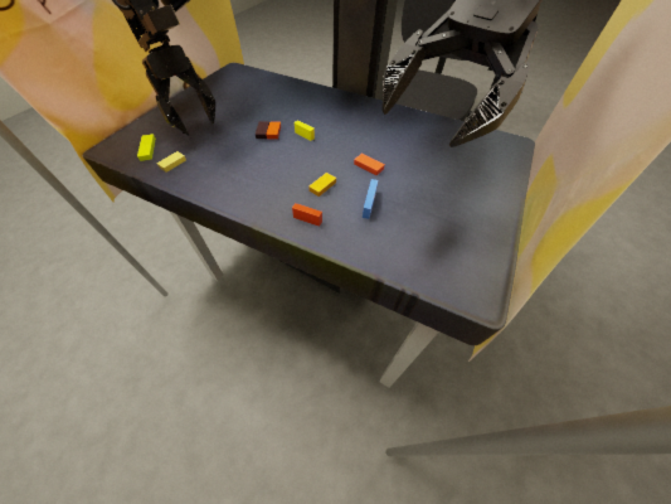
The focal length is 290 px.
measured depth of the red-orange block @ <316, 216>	53.1 cm
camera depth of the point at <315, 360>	112.0 cm
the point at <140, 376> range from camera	105.7 cm
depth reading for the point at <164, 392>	102.8 cm
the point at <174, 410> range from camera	99.7 cm
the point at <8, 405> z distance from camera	97.7 cm
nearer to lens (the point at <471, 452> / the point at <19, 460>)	the point at <471, 452>
